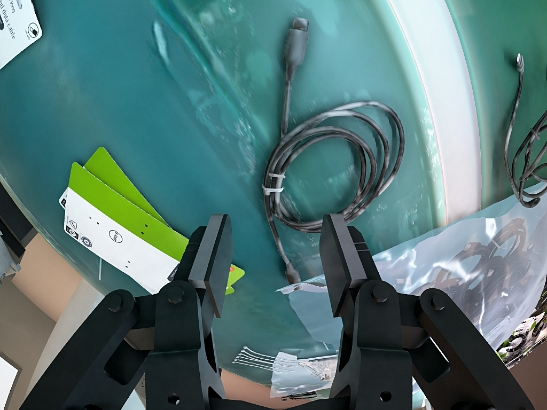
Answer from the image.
State the lateral offset of the loose dark grey coil located at 525,175 with respect to the gripper tips. Reply in plain English.
Maybe 7.5 in right.
teleop check: sideways distance from claw to the coiled dark grey cable located at 300,24? Reply in plain English.
0.5 in right, approximately.
How far do the arm's fingertips sit from point 257,202? Reply in plain English.
2.9 in from the fingertips.
The gripper needs to line up with point 237,233; what side-to-side move does that take? Reply in plain English.
It's 1.2 in left.
How far in the gripper's pointing direction does the coiled dark grey cable located at 300,24 lie beyond the fingertips? Reply in plain English.
2.3 in from the fingertips.
How far does point 76,104 sit to either side of the jaws? Reply in plain English.
From here, 5.8 in left.
Work out how far the loose dark grey coil located at 525,175 is from the camera's viewpoint. Reply in plain English.
Around 4.2 in.
